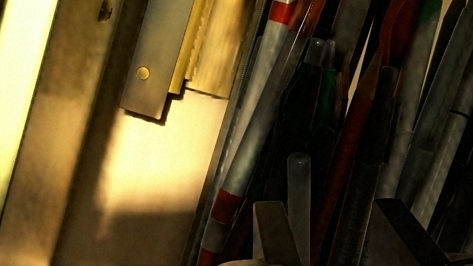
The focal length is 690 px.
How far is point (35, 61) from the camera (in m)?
0.164
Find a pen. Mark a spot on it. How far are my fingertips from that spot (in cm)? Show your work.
Where the fingertips would meet: at (324, 236), depth ~ 17.0 cm
Pen: at (421, 140), depth ~ 27.2 cm
Ahead = object depth - fingertip depth = 27.2 - 17.0 = 10.2 cm
Right of the fingertips ~ 5.0 cm
Down from the fingertips ~ -1.8 cm
Total distance = sqrt(ahead**2 + right**2 + down**2) = sqrt(10.2**2 + 5.0**2 + (-1.8)**2) = 11.5 cm
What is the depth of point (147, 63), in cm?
28.1
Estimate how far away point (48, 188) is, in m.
0.235
